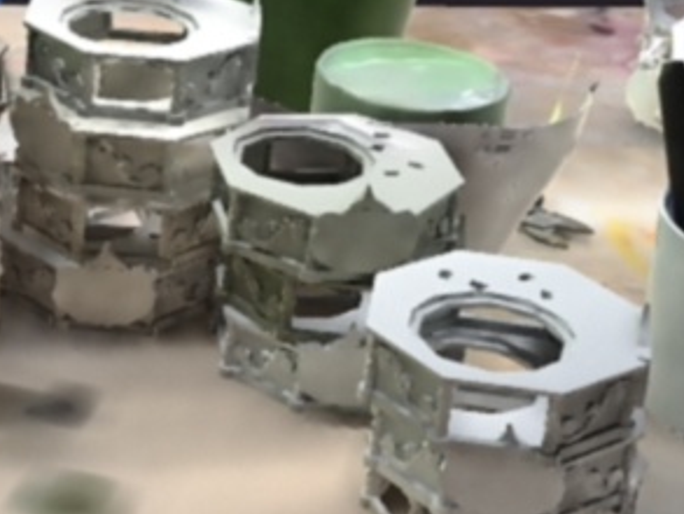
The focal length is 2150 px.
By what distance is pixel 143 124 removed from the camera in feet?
3.469

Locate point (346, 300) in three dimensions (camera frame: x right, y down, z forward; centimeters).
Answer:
(0.2, 2.3, 114.1)

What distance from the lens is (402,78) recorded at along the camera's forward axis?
1.139 m

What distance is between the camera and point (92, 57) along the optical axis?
104.2 centimetres

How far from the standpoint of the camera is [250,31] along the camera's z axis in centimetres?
107.9

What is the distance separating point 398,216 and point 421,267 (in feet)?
0.173

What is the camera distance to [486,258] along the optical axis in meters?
0.964

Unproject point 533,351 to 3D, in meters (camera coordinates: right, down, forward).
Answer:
(0.085, 0.042, 0.966)

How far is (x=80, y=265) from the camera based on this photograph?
107.4 cm

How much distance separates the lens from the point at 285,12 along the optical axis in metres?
1.230

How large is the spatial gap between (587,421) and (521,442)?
29 mm

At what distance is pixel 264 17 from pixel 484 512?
42.8 centimetres

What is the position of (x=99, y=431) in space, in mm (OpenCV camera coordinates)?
(-114, 81, 1009)

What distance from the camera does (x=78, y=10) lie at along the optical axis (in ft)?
3.590

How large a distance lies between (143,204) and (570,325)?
0.251 meters

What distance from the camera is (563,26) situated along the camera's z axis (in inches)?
61.60
